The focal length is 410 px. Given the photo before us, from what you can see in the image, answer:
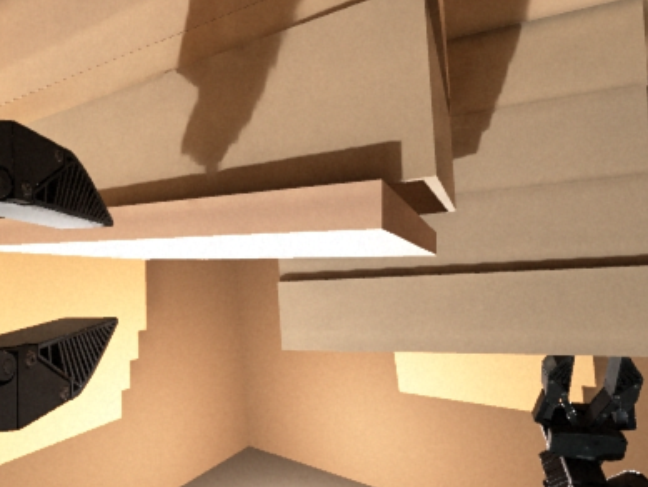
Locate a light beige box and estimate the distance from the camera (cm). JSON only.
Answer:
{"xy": [522, 327], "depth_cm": 45.5}

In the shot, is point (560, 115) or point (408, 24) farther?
point (560, 115)

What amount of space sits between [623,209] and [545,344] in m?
0.14

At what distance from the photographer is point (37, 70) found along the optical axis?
26.3cm

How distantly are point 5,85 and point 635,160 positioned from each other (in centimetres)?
54.9

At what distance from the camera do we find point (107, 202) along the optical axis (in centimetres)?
24.2

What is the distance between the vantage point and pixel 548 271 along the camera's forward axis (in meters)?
0.45

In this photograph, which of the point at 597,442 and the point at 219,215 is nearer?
the point at 219,215

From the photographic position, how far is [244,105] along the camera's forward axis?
0.21 metres

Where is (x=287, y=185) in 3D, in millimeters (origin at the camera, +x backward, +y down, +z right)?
(-207, -28, -23)

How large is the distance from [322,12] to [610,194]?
36.4cm

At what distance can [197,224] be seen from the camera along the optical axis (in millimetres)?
208

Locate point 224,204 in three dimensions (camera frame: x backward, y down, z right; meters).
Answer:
(-0.203, -0.019, -0.055)

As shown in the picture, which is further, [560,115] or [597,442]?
[597,442]

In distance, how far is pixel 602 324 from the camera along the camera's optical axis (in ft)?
1.46

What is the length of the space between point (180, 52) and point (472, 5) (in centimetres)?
30.2

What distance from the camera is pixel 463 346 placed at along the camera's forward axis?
1.515 feet

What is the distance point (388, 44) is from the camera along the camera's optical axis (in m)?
0.19
